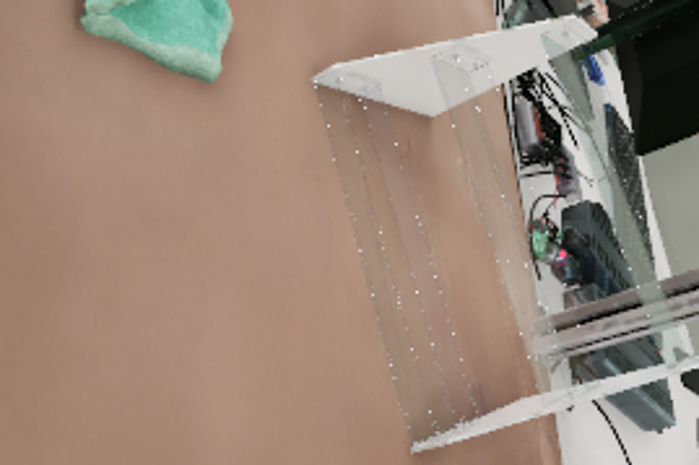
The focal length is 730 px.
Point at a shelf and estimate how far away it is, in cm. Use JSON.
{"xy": [585, 94], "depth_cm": 70.2}
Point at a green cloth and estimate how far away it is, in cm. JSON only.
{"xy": [175, 32], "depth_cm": 53.4}
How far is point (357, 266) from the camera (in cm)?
63.9
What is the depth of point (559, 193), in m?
1.169
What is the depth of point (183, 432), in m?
0.430
